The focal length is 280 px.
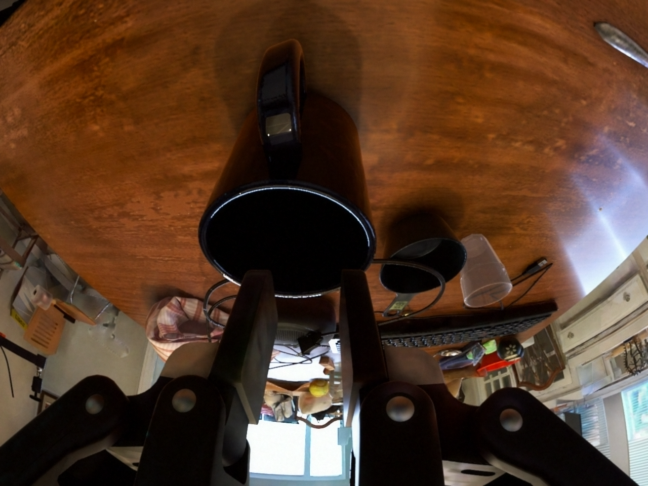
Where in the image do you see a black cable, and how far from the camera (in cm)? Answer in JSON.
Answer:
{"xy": [396, 260], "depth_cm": 22.7}

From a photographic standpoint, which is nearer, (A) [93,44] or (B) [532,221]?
(A) [93,44]

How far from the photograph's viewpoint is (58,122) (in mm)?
147

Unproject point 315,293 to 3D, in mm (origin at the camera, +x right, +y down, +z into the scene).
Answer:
(-5, 28, 155)

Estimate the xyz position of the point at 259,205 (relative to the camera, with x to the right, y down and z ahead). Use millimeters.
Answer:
(-43, -26, 187)

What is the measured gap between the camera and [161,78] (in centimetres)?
14.0

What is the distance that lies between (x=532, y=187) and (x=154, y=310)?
0.506 m

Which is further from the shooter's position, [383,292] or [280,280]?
[383,292]

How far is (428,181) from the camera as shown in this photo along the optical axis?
0.696 ft

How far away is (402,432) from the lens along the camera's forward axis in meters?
0.034

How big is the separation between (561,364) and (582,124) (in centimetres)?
179.7

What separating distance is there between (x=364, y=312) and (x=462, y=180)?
0.194 metres

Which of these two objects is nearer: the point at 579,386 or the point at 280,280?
the point at 280,280

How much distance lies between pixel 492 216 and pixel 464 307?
213 mm

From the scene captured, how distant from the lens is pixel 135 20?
4.12 inches

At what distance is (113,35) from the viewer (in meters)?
0.108

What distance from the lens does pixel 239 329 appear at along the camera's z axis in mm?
55

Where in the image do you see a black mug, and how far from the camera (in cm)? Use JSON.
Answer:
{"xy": [306, 230], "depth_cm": 18.6}

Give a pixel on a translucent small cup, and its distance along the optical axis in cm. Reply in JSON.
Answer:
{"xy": [477, 278], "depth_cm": 22.8}

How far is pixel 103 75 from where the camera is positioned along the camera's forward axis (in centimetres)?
12.8
